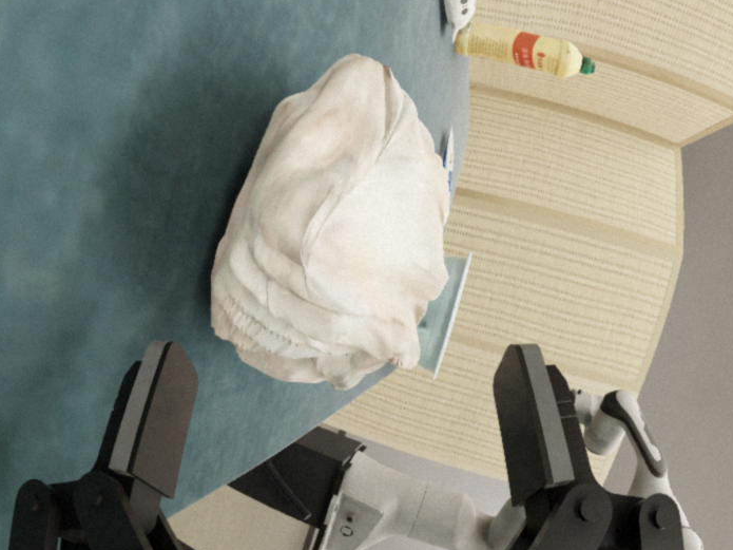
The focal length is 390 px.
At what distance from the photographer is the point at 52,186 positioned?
0.078m

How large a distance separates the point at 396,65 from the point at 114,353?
31.3cm

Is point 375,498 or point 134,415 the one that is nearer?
point 134,415

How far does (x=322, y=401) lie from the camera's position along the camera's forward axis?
1.231ft

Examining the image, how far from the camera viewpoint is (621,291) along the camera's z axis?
1.283 meters

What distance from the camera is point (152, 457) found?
7.4 cm

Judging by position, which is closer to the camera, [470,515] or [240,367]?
[240,367]

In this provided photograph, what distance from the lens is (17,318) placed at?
0.246 feet

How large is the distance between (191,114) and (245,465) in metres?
0.218

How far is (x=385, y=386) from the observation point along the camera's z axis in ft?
5.049

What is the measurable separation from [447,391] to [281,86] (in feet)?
4.803

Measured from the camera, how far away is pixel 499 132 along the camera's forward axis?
4.836 feet

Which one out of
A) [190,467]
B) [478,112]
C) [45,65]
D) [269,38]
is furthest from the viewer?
[478,112]

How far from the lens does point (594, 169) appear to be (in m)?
1.356

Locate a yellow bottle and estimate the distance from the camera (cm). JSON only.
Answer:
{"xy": [504, 39], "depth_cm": 50.7}

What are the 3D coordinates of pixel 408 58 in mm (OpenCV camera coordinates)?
(41, -212, 344)

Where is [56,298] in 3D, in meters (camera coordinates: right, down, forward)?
(-0.088, 0.006, 0.087)

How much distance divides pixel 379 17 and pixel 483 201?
124.7 cm
